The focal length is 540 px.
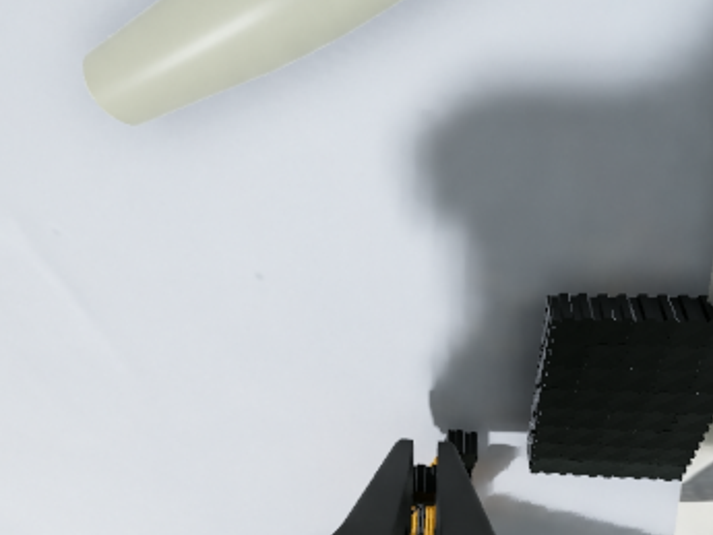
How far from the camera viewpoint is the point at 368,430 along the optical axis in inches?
4.99

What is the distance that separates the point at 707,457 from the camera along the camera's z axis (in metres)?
0.111

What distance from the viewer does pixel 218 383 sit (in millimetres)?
123

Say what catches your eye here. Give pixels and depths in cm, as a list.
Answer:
- black block plate (612, 376): 9.2 cm

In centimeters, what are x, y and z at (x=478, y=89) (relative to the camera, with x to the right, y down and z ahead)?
(1.6, -2.3, 6.7)

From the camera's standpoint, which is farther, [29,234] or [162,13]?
[29,234]

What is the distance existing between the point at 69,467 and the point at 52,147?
11.6 cm

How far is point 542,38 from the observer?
0.062 metres

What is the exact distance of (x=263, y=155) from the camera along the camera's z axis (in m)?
0.080

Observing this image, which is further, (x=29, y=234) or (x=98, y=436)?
(x=98, y=436)

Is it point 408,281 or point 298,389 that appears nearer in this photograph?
point 408,281

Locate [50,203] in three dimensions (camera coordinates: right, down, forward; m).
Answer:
(-0.051, -0.011, 0.093)

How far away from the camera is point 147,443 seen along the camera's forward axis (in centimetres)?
14.7

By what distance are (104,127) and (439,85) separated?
0.049 m

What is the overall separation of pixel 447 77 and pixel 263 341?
0.215 ft

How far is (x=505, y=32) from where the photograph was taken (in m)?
0.062

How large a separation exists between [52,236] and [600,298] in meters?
0.095

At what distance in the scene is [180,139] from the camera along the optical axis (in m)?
0.080
